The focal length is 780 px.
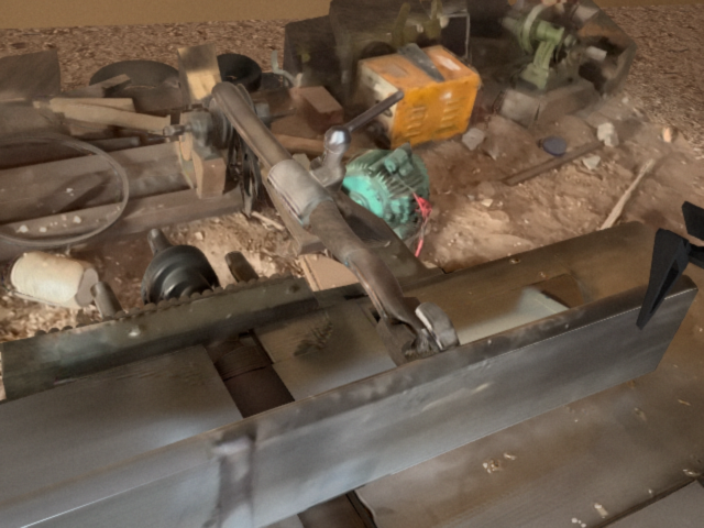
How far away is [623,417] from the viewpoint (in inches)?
31.72

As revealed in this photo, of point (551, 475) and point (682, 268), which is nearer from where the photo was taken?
point (682, 268)

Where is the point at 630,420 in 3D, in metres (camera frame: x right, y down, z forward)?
(0.286, 0.161, 0.803)

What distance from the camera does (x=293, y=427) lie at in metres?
0.590

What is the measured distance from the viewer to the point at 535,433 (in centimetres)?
77.7

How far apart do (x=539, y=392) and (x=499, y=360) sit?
98 millimetres

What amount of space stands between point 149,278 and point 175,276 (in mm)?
32

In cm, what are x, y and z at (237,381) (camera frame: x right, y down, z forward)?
(-11.8, 12.0, 80.2)

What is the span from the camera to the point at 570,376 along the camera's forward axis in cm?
75.6

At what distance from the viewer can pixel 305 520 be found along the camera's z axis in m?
0.690

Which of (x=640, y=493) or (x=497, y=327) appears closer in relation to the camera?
(x=640, y=493)

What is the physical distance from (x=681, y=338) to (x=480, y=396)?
34.9 cm

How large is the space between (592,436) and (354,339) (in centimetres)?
26.5

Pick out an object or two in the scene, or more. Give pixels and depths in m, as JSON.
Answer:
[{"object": "planer fence", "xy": [288, 454], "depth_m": 0.604}]

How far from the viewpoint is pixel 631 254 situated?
1.038m

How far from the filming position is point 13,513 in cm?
51.1

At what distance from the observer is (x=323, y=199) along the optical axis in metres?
0.881

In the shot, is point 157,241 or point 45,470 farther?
point 157,241
